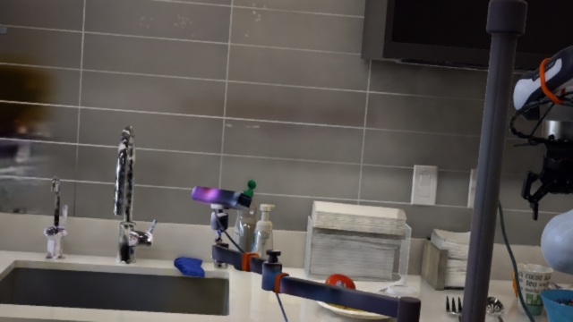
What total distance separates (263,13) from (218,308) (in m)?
0.817

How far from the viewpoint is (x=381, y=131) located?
2369 mm

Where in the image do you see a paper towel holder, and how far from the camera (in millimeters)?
[353, 259], 2284 millimeters

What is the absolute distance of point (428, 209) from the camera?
94.63 inches

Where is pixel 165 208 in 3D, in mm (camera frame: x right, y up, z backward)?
(-340, -134, -2351)

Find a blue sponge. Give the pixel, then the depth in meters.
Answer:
[189,266], 2.252 meters

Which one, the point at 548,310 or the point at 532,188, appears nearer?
the point at 548,310

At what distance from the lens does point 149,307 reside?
2.268m

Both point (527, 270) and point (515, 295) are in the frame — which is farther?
point (515, 295)

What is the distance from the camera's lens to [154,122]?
7.620 feet

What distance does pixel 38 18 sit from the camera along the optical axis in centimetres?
227.0

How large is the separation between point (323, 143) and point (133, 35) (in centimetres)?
60.4

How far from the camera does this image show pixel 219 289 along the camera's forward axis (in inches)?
89.69

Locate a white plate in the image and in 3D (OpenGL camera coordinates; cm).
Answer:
(349, 313), at (14.3, -34.5, -189.3)

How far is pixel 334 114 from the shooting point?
235.4 centimetres

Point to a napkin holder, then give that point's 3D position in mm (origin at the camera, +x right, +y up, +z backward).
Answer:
(432, 255), at (401, -258, -2294)

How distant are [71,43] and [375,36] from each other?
828mm

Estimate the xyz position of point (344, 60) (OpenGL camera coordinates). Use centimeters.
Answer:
(16.1, 28.1, -233.9)

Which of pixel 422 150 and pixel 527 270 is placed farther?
pixel 422 150

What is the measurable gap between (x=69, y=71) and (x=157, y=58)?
0.241 metres

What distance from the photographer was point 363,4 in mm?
2326
